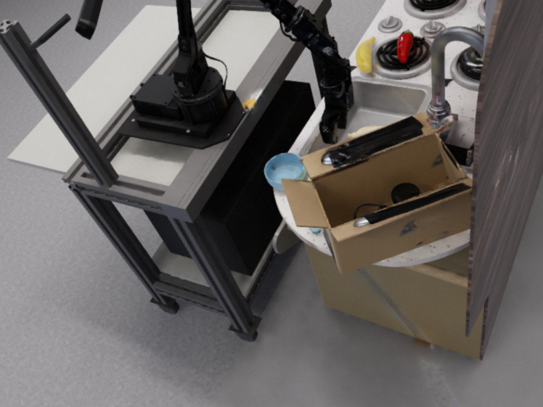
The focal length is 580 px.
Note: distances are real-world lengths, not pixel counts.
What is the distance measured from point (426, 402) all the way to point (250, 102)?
77.2 centimetres

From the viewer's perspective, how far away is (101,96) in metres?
1.406

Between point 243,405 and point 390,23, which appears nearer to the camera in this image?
point 390,23

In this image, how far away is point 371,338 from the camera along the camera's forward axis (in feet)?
4.703

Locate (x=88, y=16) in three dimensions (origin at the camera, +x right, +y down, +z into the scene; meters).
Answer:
(-0.263, -0.269, 0.829)

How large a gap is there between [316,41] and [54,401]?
1166 millimetres

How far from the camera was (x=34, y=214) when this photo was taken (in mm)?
2010

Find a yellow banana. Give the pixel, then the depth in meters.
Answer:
[366,64], 1.185 meters

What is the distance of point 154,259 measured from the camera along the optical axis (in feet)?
4.913

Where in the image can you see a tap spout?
(458, 34)

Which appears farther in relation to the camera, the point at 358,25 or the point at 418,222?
the point at 358,25

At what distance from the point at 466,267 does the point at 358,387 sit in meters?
0.451

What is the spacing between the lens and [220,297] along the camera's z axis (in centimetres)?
131.9

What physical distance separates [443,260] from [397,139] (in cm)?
30.7

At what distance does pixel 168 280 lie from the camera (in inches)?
57.58

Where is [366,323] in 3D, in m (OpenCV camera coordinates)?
(0.239, 0.304, 1.461)

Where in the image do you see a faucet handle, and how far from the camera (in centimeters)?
[451, 120], 94.8 centimeters

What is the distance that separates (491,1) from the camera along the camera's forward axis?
67.6 cm

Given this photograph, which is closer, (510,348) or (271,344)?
(510,348)

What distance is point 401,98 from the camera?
1.178 metres

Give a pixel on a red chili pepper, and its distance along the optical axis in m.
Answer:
(405,40), 1.179 m
